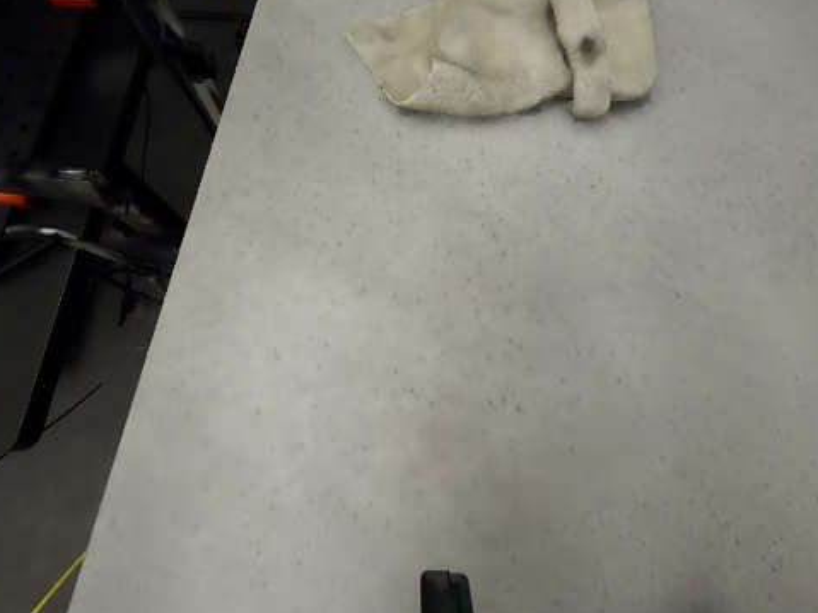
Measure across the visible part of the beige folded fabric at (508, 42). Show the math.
Actual size ≈ 21.8 cm
Edge pixels: (374, 78), (650, 5)
Size in the image = √((650 - 374)² + (78 - 5)²) = 285 px
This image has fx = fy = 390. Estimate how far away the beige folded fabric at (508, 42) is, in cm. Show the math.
Distance = focal length · actual size / size in the image = 390 · 21.8 / 285 = 29.8 cm
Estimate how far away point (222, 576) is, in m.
0.20
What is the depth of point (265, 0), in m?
0.32
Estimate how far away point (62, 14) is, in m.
0.35
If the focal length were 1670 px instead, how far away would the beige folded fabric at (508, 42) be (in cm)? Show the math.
Distance = focal length · actual size / size in the image = 1670 · 21.8 / 285 = 127.7 cm
